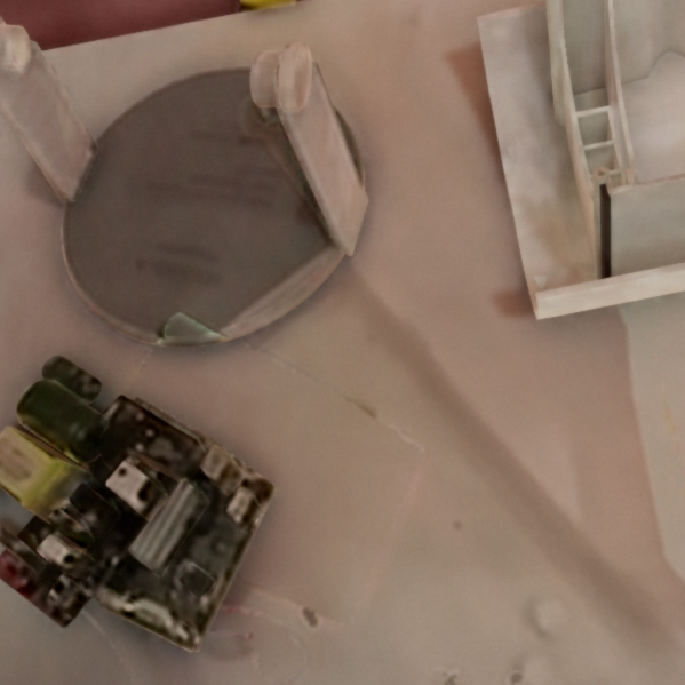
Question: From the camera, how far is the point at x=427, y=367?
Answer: Roughly 33.9 centimetres.

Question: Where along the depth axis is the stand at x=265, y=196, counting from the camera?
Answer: About 36.7 centimetres from the camera.

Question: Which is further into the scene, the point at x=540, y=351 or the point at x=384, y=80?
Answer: The point at x=384, y=80 lies farther out.

